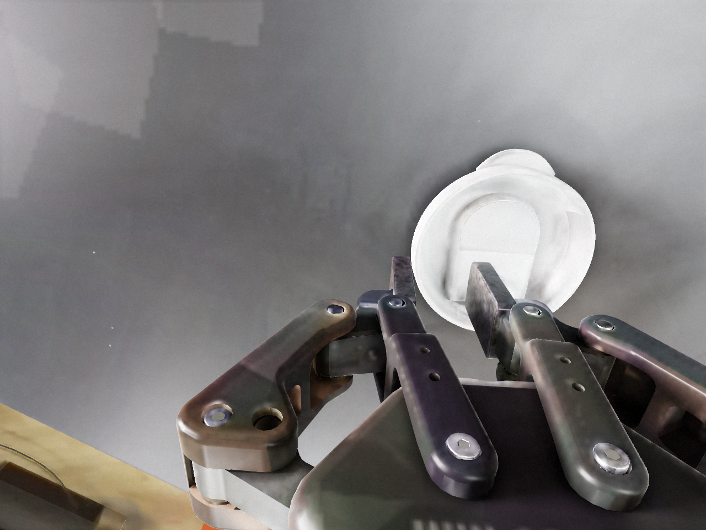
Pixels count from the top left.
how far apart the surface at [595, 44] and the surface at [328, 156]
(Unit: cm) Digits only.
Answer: 12.8
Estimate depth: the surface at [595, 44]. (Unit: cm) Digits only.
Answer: 18.1
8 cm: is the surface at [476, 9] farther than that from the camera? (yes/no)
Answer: yes
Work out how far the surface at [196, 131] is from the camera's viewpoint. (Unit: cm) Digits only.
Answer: 20.2
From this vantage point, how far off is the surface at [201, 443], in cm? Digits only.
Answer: 7.7
